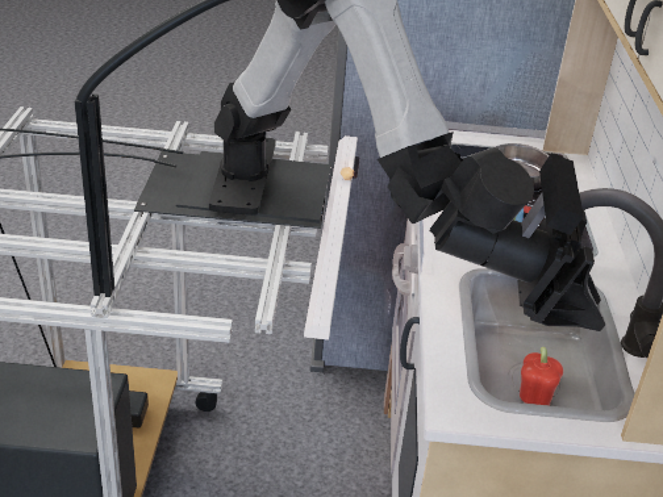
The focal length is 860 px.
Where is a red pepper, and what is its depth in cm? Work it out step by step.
Position in the image: (545, 368)
Edges: (521, 374), (561, 377)
Span in pixels = √((561 − 521)² + (377 − 374)²) = 40 px
Real span ≈ 4.5 cm
Distance = focal length × real span ÷ span in pixels = 860 × 4.5 ÷ 40 = 96.8 cm
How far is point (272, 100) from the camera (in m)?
1.121
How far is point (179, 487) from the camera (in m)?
1.568
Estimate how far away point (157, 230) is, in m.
2.230
